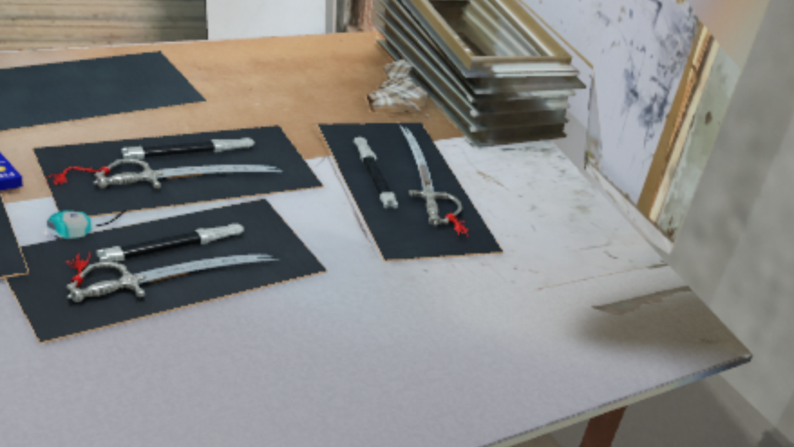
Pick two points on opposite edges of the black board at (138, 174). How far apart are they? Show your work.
Actual span ≈ 52.0 cm
Edge pixels: (47, 183), (305, 159)
Span in the image = √((305 - 47)² + (183 - 159)²) = 259 px
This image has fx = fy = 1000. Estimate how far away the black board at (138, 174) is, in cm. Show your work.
Depth = focal length × actual span / span in the image = 1000 × 52.0 / 259 = 200.8 cm
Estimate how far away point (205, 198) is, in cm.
197.7
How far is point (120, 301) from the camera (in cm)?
169.7
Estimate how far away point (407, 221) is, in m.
2.051
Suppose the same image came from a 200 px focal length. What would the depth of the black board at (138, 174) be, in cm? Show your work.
Depth = focal length × actual span / span in the image = 200 × 52.0 / 259 = 40.2 cm
